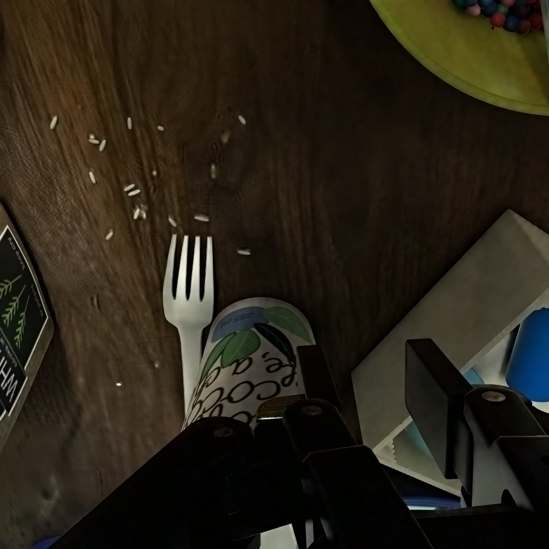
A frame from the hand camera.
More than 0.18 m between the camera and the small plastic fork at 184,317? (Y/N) Y.
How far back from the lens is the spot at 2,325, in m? I'd say 0.265 m.
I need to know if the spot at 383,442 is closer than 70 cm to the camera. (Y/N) Y.
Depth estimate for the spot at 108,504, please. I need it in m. Its depth is about 0.094 m.
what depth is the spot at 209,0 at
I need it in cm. Close to 23.8 cm.
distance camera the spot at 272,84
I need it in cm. It's roughly 25.8 cm from the lens.
